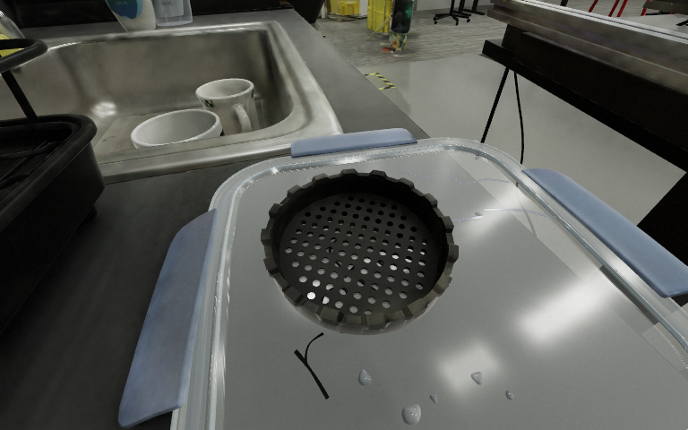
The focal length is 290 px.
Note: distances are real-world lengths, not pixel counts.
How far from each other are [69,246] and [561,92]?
436 mm

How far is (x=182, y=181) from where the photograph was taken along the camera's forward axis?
18.5 cm

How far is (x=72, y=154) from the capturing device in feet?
0.40

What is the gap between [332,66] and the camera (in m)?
0.36

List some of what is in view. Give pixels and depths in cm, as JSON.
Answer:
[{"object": "black dish rack", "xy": [27, 54], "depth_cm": 10.8}, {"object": "sink strainer", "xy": [338, 204], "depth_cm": 13.6}]

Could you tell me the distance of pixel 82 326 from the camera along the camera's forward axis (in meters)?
0.11

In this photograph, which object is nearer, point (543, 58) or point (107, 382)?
point (107, 382)

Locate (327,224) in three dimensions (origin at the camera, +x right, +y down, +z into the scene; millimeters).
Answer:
(-7, 4, 125)

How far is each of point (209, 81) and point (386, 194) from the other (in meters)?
0.64

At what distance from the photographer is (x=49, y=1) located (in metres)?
0.63

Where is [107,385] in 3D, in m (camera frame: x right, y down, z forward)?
(-0.080, 0.058, 0.097)

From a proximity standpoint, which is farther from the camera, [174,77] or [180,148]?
[174,77]

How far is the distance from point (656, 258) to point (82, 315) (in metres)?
0.23

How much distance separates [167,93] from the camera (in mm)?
607

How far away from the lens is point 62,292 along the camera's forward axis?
125mm

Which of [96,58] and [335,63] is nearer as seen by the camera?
[335,63]

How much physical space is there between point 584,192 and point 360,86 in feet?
0.75

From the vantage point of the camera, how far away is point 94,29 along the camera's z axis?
611 mm
